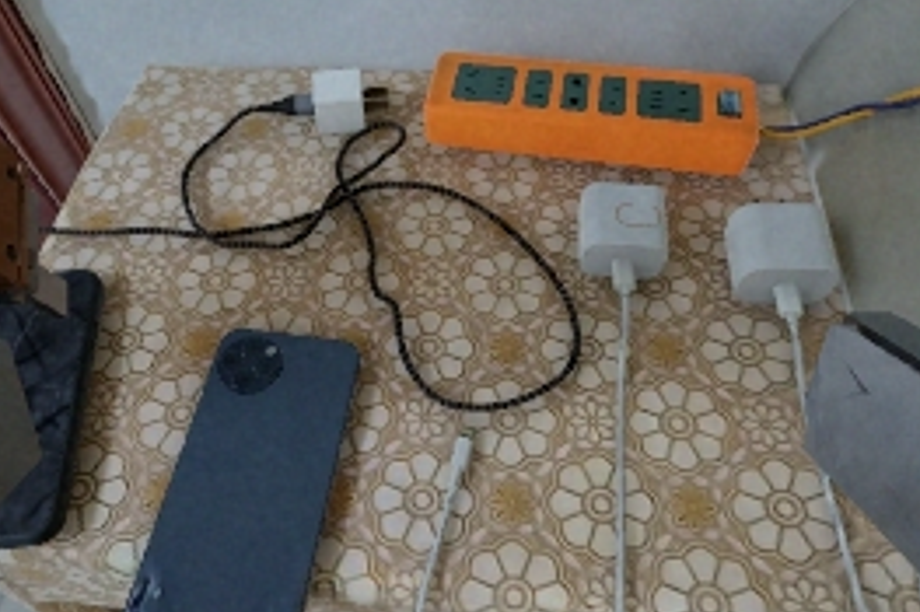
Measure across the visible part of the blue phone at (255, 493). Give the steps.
True size: about 7.2 cm
Endpoints: (171, 474), (328, 510)
Apparent size = sqrt((328 - 171)^2 + (510 - 474)^2) = 161 px
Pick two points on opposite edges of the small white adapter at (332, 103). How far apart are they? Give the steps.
True size: about 7.2 cm
Endpoints: (270, 103), (388, 103)
Apparent size = 388 - 270 = 118 px
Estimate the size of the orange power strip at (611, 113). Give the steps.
True size: about 18.5 cm
Endpoints: (427, 97), (758, 127)
Apparent size = sqrt((758 - 427)^2 + (127 - 97)^2) = 332 px
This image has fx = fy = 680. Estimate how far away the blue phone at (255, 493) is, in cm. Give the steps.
Distance = focal length * true size / apparent size = 680 * 7.2 / 161 = 30.4 cm
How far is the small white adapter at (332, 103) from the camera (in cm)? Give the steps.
Distance = focal length * true size / apparent size = 680 * 7.2 / 118 = 41.5 cm
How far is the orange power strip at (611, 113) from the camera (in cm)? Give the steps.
Distance = focal length * true size / apparent size = 680 * 18.5 / 332 = 37.9 cm
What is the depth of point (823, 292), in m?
0.329
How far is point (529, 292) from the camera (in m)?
0.355
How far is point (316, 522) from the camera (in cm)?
28.6
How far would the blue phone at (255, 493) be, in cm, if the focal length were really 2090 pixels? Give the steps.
Distance = focal length * true size / apparent size = 2090 * 7.2 / 161 = 93.5 cm
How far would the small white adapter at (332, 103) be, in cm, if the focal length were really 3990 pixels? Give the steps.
Distance = focal length * true size / apparent size = 3990 * 7.2 / 118 = 243.5 cm
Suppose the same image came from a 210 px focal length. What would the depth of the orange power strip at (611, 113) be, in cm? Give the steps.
Distance = focal length * true size / apparent size = 210 * 18.5 / 332 = 11.7 cm
